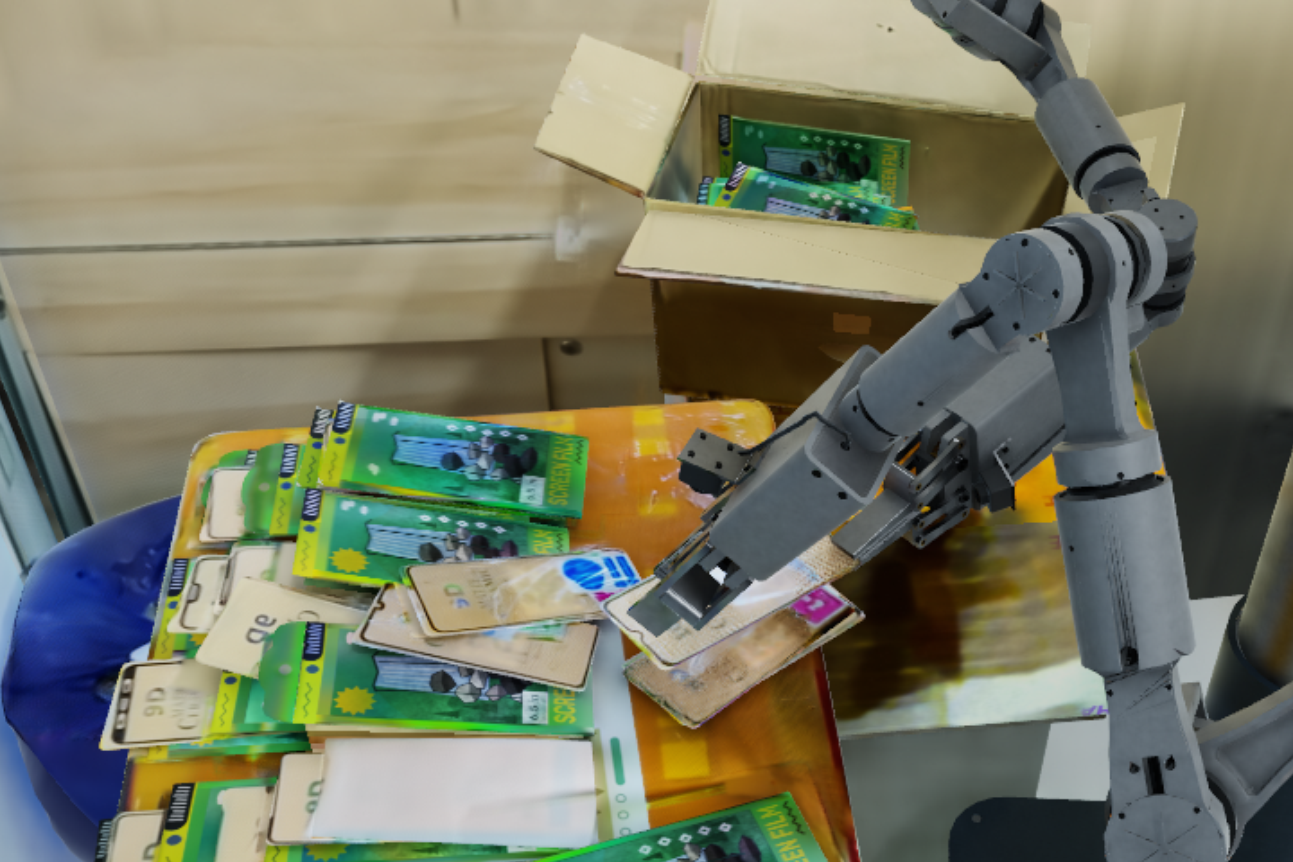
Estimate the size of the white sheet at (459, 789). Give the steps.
True span ~ 17.2 cm
Opposite edges: (319, 783), (596, 795)
Span in pixels = sqrt((596 - 319)**2 + (795 - 783)**2) = 277 px
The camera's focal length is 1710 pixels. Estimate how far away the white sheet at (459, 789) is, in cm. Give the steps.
Depth = focal length * true span / span in pixels = 1710 * 17.2 / 277 = 106.2 cm
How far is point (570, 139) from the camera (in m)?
1.504
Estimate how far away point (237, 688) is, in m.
1.132
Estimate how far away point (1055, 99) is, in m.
1.368
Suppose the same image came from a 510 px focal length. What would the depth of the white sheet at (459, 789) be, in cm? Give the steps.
Depth = focal length * true span / span in pixels = 510 * 17.2 / 277 = 31.7 cm
